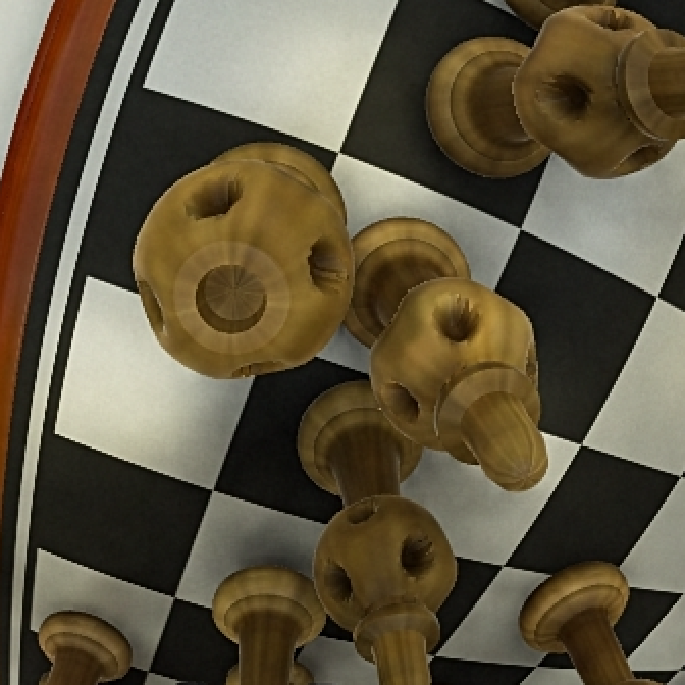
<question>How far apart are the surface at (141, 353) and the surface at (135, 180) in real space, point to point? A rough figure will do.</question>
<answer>4 centimetres</answer>
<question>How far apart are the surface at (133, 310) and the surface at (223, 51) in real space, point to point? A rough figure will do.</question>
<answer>5 centimetres</answer>
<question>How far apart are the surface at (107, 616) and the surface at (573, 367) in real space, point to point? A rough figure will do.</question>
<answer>14 centimetres</answer>
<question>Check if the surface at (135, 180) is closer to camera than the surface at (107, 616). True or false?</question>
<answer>true</answer>
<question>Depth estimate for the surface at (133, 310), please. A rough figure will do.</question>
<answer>11 centimetres</answer>
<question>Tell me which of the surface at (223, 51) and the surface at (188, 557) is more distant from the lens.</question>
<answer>the surface at (188, 557)</answer>
